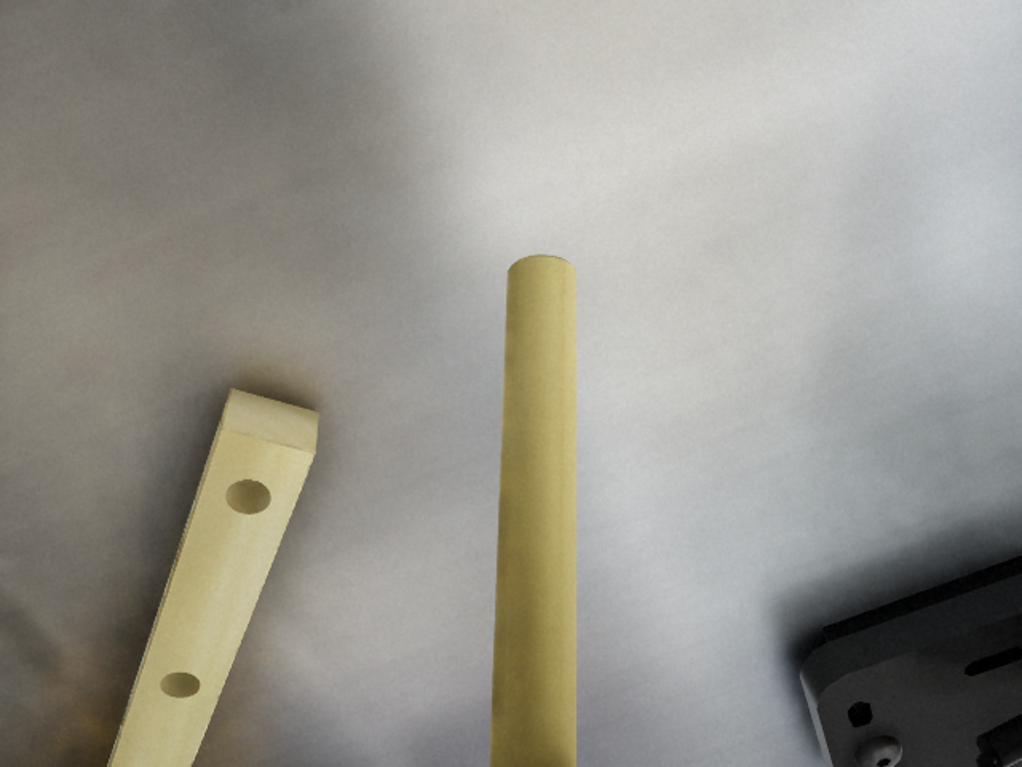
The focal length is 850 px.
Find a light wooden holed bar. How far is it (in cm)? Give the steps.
Position in the image: (227, 539)
Edge pixels: (169, 575), (255, 603)
Span in pixels = √((255 − 169)² + (603 − 575)²) = 90 px
Real span ≈ 1.8 cm
Distance from the camera = focal length × real span / span in pixels = 850 × 1.8 / 90 = 17.0 cm
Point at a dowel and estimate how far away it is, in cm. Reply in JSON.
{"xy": [537, 604], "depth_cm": 9.1}
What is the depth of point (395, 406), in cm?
16.8
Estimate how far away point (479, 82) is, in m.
0.138
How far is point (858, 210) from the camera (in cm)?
15.9
